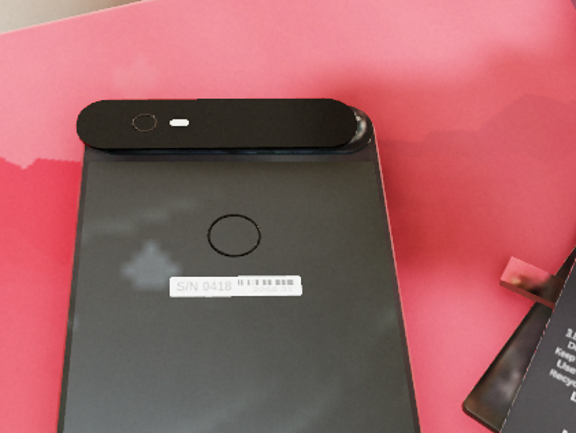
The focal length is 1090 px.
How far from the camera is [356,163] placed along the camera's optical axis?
277 mm

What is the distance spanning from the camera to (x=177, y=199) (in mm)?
266

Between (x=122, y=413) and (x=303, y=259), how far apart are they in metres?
0.06

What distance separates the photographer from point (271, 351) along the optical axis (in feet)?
0.79

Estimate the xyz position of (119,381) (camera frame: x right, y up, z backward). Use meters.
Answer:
(-0.036, -0.035, -0.234)

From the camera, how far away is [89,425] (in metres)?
0.23

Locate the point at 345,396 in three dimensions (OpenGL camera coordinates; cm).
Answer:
(1.2, -3.8, -23.5)

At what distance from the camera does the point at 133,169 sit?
0.27 m

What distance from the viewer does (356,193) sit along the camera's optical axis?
0.887 ft

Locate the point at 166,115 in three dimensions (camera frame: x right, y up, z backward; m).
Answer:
(-0.032, 0.026, -0.281)

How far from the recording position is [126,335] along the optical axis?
0.24 meters

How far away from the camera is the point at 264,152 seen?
27.6 cm

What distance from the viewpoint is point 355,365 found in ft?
0.79
